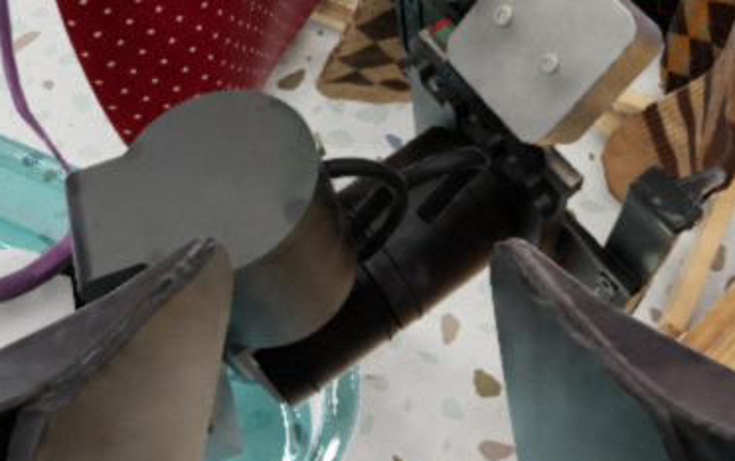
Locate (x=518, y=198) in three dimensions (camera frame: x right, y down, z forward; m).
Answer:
(0.052, -0.011, 0.260)

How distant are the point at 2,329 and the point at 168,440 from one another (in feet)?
0.44

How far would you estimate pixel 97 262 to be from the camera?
7.55 inches

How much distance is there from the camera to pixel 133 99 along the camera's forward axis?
0.39 meters

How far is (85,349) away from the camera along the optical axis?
8.9cm

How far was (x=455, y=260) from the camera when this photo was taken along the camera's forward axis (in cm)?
26.8

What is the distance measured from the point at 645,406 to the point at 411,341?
0.39 meters

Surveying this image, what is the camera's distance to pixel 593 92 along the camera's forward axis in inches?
7.73

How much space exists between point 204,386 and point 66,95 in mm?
483

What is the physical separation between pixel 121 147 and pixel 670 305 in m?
0.37

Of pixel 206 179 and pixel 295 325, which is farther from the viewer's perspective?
pixel 295 325

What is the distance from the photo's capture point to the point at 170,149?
8.09 inches

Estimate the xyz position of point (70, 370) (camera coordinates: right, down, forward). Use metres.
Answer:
(-0.032, 0.015, 0.083)

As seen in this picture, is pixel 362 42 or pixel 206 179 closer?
pixel 206 179

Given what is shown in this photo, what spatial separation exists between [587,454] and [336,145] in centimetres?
44.8

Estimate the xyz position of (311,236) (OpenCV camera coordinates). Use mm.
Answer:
(-15, 2, 198)

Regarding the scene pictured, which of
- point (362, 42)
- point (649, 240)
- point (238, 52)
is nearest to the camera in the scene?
point (649, 240)

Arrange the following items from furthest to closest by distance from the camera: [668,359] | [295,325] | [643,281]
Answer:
[643,281] > [295,325] > [668,359]

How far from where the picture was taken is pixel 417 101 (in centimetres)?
28.9

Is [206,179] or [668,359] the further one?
[206,179]

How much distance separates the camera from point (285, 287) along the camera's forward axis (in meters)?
0.20

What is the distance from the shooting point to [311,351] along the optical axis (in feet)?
0.84

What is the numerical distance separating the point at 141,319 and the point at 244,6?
0.34m
